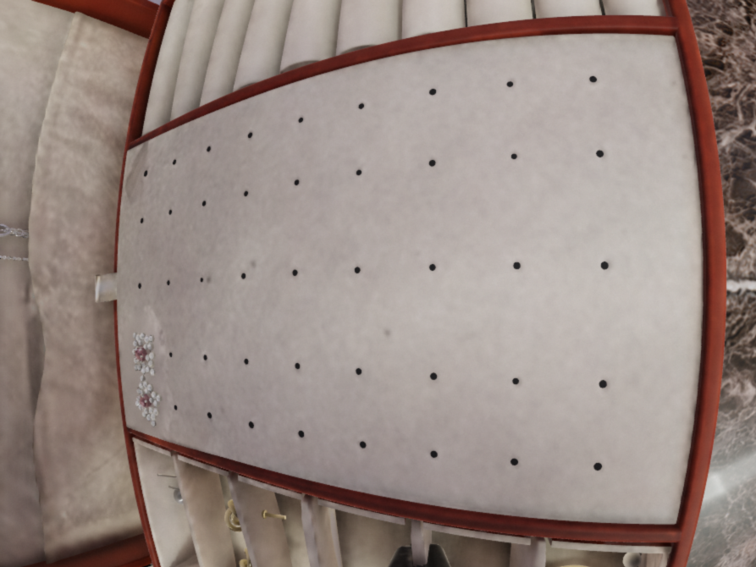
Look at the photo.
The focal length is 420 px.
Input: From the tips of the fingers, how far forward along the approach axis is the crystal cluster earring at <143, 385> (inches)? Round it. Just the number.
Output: 1
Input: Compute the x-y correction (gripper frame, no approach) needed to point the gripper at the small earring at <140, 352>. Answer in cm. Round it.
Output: 8 left, 4 up
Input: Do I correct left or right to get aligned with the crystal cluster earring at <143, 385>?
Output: left
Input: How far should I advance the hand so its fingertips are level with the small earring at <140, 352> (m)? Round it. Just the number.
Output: 0.03
